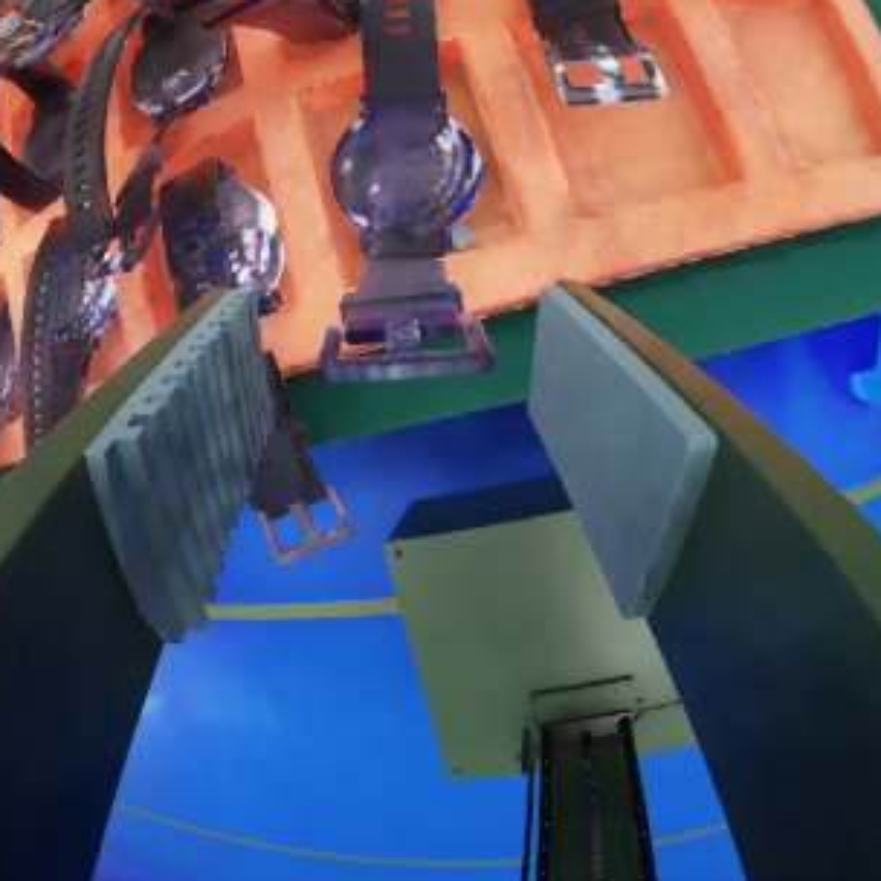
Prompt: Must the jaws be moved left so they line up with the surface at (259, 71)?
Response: yes

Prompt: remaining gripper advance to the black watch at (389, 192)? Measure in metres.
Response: Approximately 0.074m.

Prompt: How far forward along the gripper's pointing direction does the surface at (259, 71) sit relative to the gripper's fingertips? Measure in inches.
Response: About 4.0in, forward only.

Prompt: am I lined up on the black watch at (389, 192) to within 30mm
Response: yes

